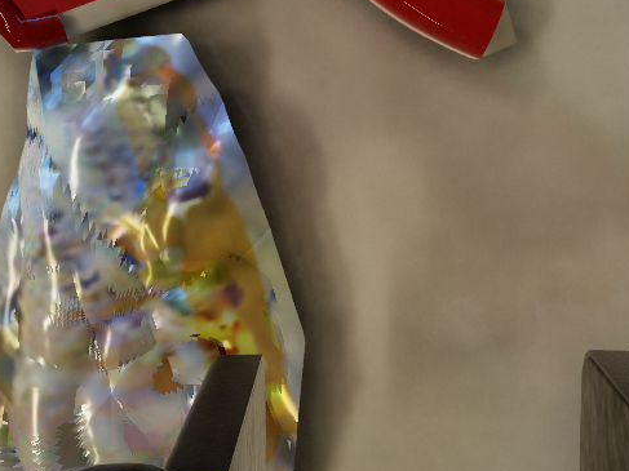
Roughly how much farther back than the mug shard at (434, 3) is the surface at (379, 395) in mm? Leave out the unit.
=> 26
Along the viewing direction, how far away is the surface at (131, 325) in mm? Leave out the unit.
=> 132
Is the surface at (605, 452) at a shallower depth than the surface at (494, 186)? Answer yes or no.
=> yes
Measure how far the mug shard at (434, 3) and the surface at (335, 98) are from each other. Report lengths in mm. Leave out the unit.
=> 24
Depth of the surface at (530, 88) from the viewer in mm? Leave out the unit.
=> 145
how far the surface at (530, 88) from the surface at (345, 44)
Report lengths in mm. Leave out the unit.
=> 28
If I'm looking through this camera, how far away is the surface at (335, 98) in mm? Leave out the unit.
=> 146
